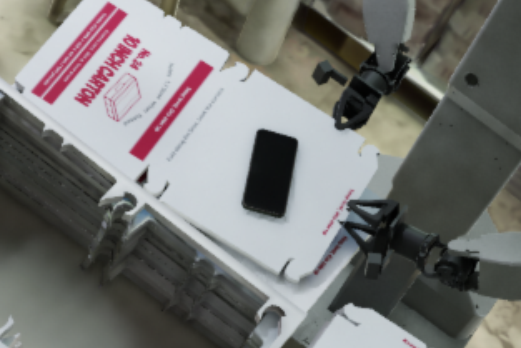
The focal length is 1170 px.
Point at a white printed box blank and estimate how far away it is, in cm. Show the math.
Location: (192, 122)
Opposite edges: (50, 37), (344, 222)
Size in the image = √((344 - 50)² + (222 - 37)²) = 347 px
Actual size ≈ 62.2 cm
Distance from the camera = focal length · actual size / size in the image = 1170 · 62.2 / 347 = 209.7 cm
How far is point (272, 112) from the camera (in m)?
2.17
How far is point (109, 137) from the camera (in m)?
2.06
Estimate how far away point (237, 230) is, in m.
2.06
